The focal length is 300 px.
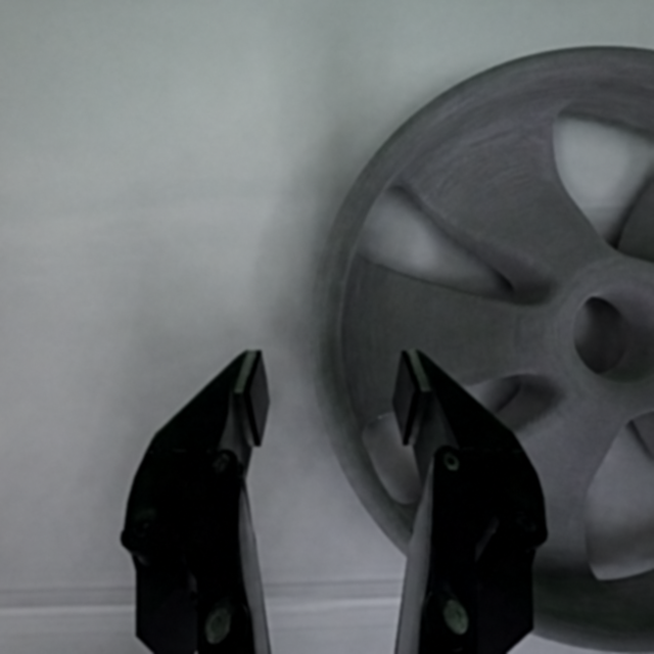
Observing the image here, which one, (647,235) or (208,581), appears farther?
(647,235)

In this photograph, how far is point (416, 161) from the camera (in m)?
0.169

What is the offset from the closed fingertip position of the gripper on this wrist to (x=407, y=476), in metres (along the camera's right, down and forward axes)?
(0.046, 0.072, 0.064)

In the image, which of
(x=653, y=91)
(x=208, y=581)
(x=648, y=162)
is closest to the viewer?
(x=208, y=581)

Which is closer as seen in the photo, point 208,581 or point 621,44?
point 208,581

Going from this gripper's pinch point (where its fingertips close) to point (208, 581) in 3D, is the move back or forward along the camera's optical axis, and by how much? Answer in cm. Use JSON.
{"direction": "back", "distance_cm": 7.1}

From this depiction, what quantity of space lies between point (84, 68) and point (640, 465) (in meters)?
0.428

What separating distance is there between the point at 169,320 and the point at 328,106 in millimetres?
170

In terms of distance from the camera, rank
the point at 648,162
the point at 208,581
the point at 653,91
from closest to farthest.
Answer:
the point at 208,581
the point at 653,91
the point at 648,162

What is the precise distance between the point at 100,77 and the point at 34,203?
0.093m

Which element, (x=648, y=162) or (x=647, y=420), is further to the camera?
(x=648, y=162)

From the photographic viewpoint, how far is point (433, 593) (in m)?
0.045

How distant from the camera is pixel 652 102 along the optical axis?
0.543 feet

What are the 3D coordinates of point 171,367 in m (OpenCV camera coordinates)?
(-0.096, 0.025, 0.186)

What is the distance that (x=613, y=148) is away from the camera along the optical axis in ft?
0.634

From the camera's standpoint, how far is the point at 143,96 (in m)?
0.195

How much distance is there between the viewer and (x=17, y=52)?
19.7 cm

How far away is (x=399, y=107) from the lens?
19.5 cm

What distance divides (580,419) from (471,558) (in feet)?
0.427

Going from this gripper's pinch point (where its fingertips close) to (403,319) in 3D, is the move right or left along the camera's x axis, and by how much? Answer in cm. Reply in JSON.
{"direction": "right", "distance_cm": 4.1}

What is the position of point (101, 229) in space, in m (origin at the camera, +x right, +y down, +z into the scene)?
(-0.142, -0.062, 0.191)

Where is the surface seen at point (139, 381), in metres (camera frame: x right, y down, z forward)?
(-0.115, 0.034, 0.186)

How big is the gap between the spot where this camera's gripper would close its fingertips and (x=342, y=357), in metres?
0.046

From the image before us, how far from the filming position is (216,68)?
0.196 metres

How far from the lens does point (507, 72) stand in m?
0.147

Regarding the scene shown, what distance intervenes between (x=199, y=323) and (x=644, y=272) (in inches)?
9.17

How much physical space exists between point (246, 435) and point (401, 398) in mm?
56
